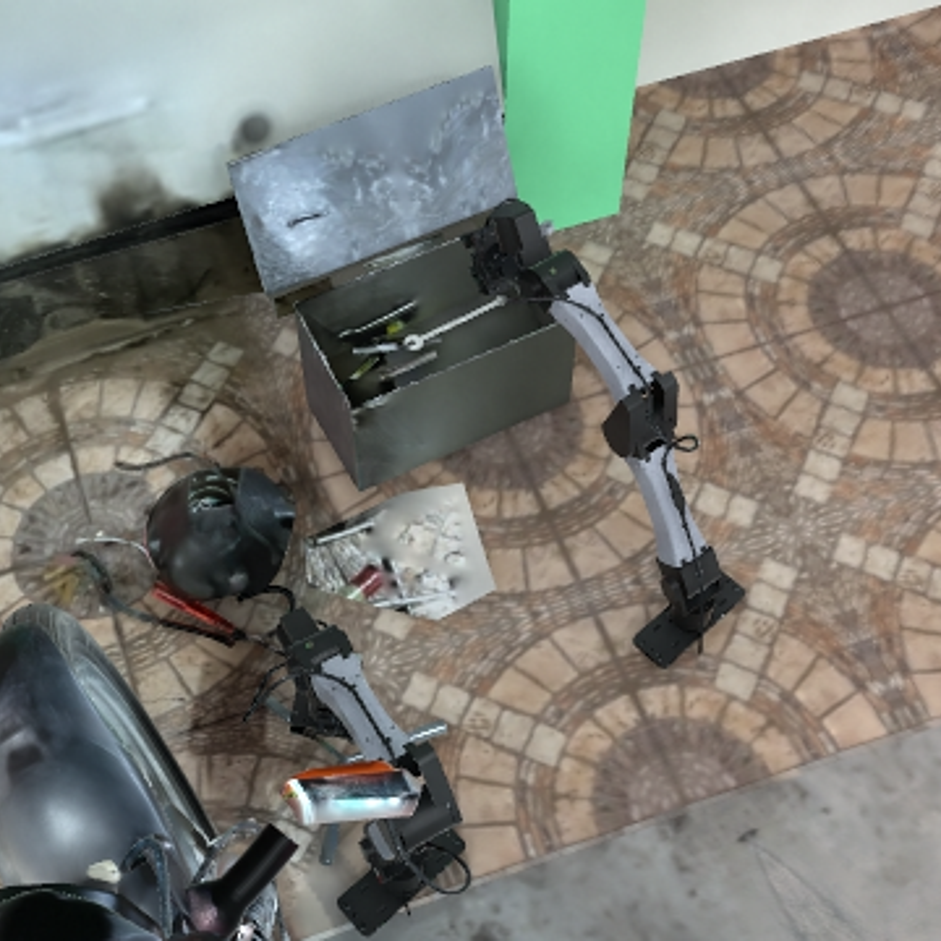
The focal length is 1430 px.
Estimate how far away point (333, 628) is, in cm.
186.9
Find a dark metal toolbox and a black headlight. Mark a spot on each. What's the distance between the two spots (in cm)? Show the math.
Dark metal toolbox: at (521, 369), depth ≈ 242.1 cm
Black headlight: at (231, 529), depth ≈ 227.6 cm
Difference across the image ≈ 54.4 cm
Depth difference = 242.1 - 227.6 = 14.5 cm
Straight-line distance = sqrt(difference across the image^2 + depth difference^2) = sqrt(54.4^2 + 14.5^2) = 56.3 cm
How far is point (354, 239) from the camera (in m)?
2.362
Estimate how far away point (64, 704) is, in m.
1.423
